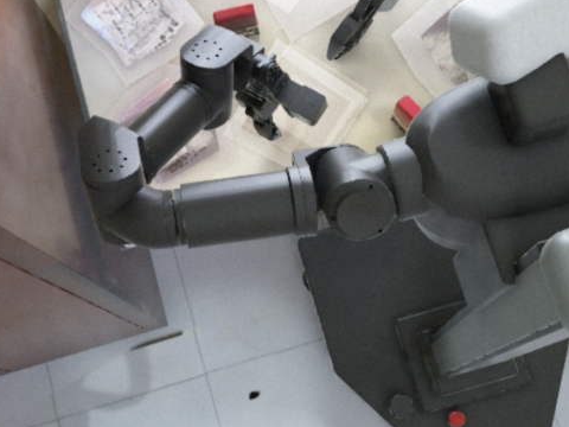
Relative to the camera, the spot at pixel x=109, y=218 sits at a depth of 4 feet.
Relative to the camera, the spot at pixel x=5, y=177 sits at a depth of 4 feet.
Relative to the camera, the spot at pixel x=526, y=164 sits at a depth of 4 feet.
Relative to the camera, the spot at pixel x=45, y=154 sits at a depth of 5 feet.
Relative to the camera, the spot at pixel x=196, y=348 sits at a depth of 8 feet.
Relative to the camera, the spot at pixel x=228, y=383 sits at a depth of 8 feet.
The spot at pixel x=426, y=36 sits 5 feet from the camera.
